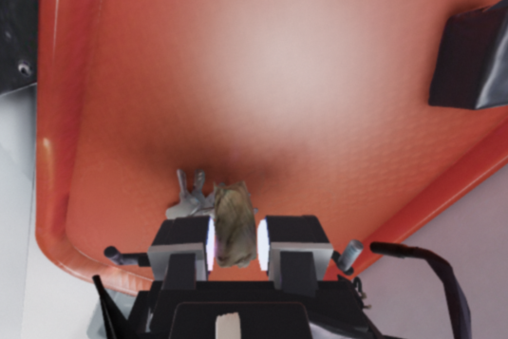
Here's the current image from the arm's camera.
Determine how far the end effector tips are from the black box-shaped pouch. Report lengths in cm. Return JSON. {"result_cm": 15.3}
